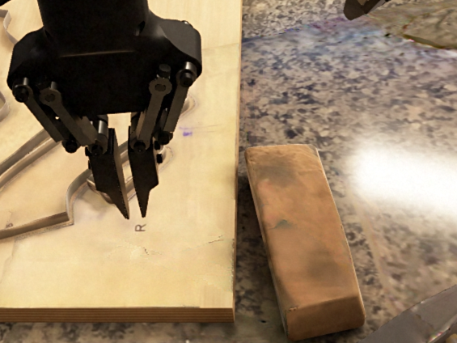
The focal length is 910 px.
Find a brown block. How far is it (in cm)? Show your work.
Pixel: (277, 190)
Opposite edges: (264, 246), (343, 228)
Apparent size = sqrt((343 - 264)**2 + (246 - 228)**2) = 81 px
Physical size ~ 4.6 cm
Distance from the camera = focal length * physical size / apparent size = 910 * 4.6 / 81 = 51.7 cm
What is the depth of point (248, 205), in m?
0.579
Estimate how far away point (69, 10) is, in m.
0.389
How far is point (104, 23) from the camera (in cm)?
39.3
